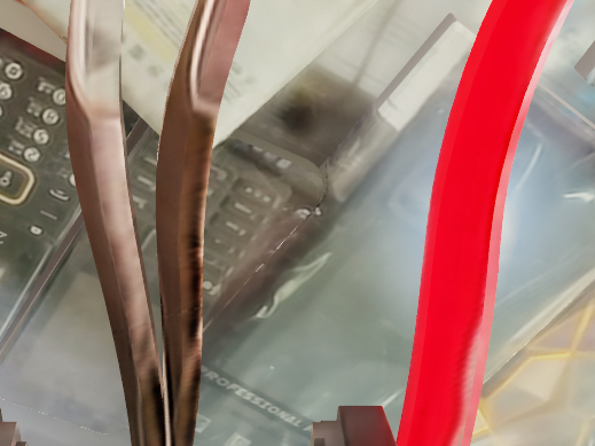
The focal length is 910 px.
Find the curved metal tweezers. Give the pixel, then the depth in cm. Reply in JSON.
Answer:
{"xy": [180, 156], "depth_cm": 9.9}

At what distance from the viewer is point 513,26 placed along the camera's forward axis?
0.093 m

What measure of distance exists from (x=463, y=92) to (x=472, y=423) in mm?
47

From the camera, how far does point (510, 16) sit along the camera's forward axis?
0.093 m

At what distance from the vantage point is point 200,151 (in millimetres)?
99

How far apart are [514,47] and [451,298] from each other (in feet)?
0.100

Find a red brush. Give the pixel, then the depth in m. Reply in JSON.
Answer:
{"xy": [452, 362], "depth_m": 0.114}

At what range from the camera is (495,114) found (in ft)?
0.319

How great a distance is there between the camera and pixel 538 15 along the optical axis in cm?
9.2

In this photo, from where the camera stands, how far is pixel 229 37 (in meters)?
0.093

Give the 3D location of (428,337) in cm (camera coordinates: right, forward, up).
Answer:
(1.6, 11.4, -1.4)

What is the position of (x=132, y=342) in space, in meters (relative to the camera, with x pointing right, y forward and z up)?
(-0.021, 0.112, -0.015)

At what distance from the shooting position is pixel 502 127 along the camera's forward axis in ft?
0.323

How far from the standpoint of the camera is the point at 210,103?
3.81 inches

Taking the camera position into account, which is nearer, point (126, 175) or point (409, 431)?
point (126, 175)
